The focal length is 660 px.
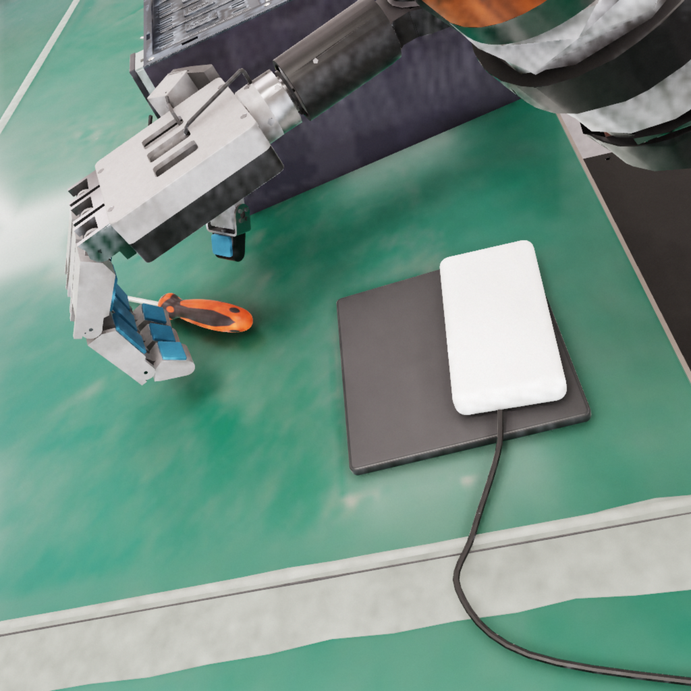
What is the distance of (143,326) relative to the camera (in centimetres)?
54.9

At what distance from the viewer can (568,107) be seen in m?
0.219

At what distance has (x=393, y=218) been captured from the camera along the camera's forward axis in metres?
0.626

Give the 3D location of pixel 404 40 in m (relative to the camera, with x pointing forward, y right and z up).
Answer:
(0.447, 0.040, 0.208)

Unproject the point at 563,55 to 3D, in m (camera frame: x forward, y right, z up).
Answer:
(0.202, 0.067, 0.089)

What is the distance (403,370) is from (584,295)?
0.147 meters

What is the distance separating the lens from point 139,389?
23.30 inches

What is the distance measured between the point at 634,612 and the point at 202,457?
319 millimetres

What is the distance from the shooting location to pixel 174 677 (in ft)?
1.348

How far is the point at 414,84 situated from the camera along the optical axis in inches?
25.43

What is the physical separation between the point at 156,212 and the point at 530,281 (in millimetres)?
264

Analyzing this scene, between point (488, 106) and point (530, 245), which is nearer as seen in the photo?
point (530, 245)

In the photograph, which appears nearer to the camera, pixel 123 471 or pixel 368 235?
pixel 123 471

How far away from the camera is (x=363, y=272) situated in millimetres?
591

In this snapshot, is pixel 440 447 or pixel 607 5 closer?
pixel 607 5

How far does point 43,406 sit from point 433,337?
0.377m

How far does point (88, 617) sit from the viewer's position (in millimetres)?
458

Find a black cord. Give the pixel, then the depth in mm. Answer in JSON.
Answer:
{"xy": [474, 528], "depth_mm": 402}
